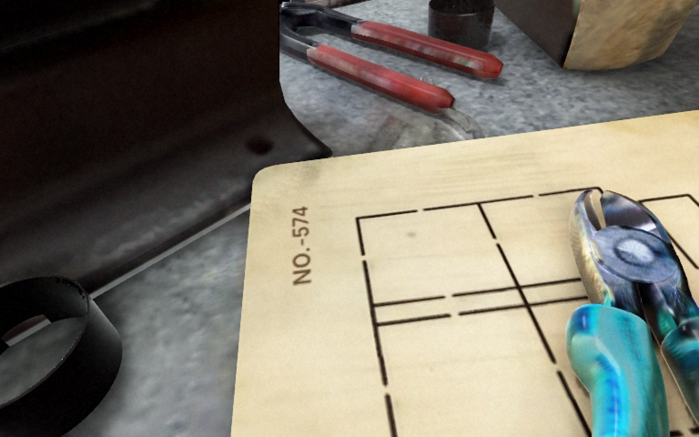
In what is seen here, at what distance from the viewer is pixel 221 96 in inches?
8.17

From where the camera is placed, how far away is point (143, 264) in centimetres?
17.6

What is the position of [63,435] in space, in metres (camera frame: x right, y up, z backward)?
(-0.084, -0.064, -0.132)

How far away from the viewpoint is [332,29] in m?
0.329

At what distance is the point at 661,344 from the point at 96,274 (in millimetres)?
182

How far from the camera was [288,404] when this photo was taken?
11.3cm

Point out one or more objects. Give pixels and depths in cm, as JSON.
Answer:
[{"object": "grey frayed strand", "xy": [478, 133], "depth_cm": 20.7}, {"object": "teal handled pliers", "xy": [605, 335], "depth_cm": 10.3}, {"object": "black ring", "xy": [48, 404], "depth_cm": 12.3}]

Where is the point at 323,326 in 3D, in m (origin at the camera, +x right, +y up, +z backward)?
(-0.007, -0.031, -0.129)

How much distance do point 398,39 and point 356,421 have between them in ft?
0.809

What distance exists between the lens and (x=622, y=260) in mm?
121

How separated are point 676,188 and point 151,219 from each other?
200 millimetres

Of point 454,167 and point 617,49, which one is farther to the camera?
point 617,49

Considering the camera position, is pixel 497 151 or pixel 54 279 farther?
pixel 497 151

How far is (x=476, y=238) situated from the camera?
0.491ft

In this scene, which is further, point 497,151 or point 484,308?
point 497,151

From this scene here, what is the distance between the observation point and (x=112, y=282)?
0.170 m

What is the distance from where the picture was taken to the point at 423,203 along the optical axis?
0.539 ft

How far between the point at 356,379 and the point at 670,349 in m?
0.076
